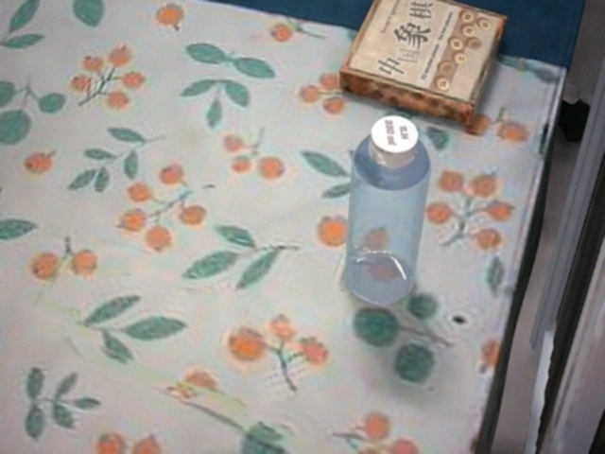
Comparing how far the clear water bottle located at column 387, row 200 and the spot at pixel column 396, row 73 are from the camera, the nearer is the clear water bottle located at column 387, row 200.
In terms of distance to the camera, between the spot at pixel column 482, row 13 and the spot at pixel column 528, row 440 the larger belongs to the spot at pixel column 528, row 440.
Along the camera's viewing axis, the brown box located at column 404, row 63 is 112.3 centimetres out.
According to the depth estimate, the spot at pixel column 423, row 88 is 110.8 centimetres from the camera.
